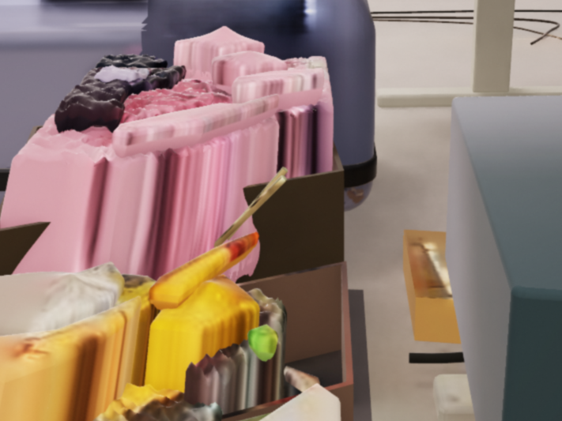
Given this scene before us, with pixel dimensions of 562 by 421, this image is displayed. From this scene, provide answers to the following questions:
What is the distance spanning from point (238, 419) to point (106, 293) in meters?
0.147

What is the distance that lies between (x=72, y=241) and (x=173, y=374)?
0.180 m

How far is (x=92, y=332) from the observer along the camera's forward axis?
2.205ft

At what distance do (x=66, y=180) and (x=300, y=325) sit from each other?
25.1 centimetres

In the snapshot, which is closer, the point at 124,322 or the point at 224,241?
the point at 124,322

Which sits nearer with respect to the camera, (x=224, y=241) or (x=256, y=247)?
(x=224, y=241)

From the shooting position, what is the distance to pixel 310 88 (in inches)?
37.94

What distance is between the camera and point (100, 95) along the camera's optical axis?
3.060ft

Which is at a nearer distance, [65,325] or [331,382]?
[65,325]

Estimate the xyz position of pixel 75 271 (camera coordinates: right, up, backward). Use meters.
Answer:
(-0.173, -0.051, -0.823)

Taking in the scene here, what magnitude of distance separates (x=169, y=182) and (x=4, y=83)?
1.572ft

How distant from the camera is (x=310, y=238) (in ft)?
3.090

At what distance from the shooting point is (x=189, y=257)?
0.844 meters

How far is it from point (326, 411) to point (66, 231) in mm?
303

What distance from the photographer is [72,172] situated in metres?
0.830

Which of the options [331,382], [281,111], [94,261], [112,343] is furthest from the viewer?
[281,111]

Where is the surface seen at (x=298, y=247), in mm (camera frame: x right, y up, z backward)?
(17, -36, -940)

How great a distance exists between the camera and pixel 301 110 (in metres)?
0.958

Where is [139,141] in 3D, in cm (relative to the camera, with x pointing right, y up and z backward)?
(-12.0, 5.8, -83.0)

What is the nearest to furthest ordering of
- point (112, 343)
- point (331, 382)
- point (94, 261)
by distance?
point (112, 343), point (94, 261), point (331, 382)

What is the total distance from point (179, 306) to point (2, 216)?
19.9cm

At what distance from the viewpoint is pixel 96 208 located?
0.825 m

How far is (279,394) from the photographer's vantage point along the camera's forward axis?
0.737 metres
